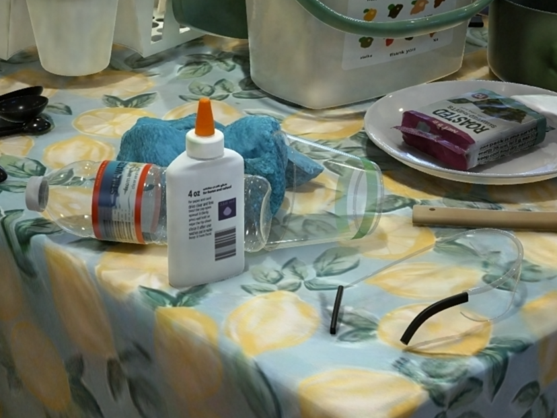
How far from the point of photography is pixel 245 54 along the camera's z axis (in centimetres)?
170.3

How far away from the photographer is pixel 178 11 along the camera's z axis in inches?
64.09

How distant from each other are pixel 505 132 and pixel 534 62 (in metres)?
0.173

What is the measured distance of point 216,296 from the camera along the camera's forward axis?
48.32 inches

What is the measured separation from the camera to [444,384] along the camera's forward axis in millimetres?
1119

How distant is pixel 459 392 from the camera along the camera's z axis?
3.701 feet

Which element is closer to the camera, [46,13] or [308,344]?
[308,344]

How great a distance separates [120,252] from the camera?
1.290m

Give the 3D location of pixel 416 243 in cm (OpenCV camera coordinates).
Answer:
(11.2, 2.8, 131.2)

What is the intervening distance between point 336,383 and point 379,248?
20.9cm

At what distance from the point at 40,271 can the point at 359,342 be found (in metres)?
0.299

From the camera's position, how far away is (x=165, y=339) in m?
1.215

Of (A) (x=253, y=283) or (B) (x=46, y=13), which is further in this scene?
(B) (x=46, y=13)

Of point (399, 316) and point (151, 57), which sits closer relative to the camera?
point (399, 316)

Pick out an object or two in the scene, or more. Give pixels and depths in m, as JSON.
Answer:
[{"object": "wooden utensil", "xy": [477, 217], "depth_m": 1.334}, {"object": "clear plastic bottle", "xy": [134, 214], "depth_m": 1.271}, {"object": "seaweed snack package", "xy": [469, 129], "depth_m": 1.428}, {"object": "safety glasses", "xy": [481, 305], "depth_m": 1.184}, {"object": "white glue bottle", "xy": [202, 260], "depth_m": 1.234}]

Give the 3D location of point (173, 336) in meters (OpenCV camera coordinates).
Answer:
(-0.078, 0.094, 1.206)

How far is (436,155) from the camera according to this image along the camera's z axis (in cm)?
144.6

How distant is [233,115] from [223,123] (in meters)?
0.022
